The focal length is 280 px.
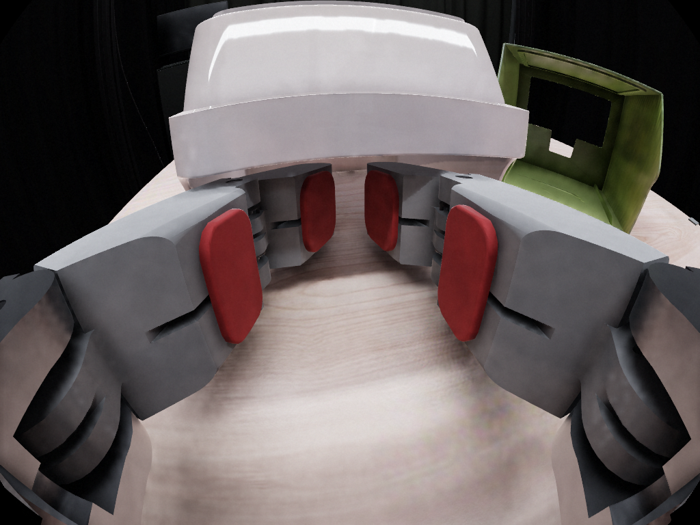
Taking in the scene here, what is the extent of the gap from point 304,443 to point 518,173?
0.979 feet

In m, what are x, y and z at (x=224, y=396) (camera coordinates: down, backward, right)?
(0.043, -0.077, -0.040)

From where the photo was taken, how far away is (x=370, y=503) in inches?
2.09

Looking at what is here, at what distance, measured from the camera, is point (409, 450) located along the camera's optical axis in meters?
0.07

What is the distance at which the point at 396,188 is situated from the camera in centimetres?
9.9

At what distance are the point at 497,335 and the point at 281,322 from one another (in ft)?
0.25

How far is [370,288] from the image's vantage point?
119mm

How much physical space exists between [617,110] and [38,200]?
169.2 centimetres

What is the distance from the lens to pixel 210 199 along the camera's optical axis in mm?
60

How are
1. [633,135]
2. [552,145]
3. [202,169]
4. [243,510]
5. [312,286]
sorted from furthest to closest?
[552,145]
[633,135]
[312,286]
[202,169]
[243,510]

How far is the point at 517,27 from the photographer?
39.34 inches

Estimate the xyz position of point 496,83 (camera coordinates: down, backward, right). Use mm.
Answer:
(-74, -90, 61)

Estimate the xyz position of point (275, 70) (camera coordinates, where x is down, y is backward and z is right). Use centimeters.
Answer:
(-6.1, -7.4, -2.4)

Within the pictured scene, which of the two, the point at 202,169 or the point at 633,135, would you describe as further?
the point at 633,135

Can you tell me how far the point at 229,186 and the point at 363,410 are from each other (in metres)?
0.08

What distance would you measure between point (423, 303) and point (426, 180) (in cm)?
4.9

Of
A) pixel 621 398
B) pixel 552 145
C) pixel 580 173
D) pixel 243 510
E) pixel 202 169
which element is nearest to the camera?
pixel 621 398

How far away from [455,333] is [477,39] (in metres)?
0.12

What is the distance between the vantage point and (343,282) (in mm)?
122

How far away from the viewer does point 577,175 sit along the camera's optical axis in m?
0.26

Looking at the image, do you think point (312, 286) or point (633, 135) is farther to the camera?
point (633, 135)

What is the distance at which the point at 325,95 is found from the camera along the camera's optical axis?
0.222ft

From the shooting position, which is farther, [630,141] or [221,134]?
[630,141]
